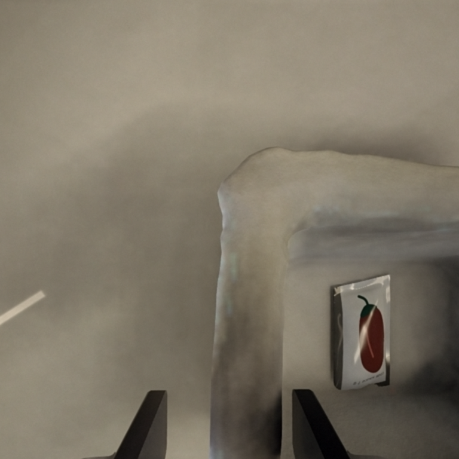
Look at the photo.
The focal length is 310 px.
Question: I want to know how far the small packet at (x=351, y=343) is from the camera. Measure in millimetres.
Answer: approx. 170 mm

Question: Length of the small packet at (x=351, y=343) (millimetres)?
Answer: approx. 60 mm

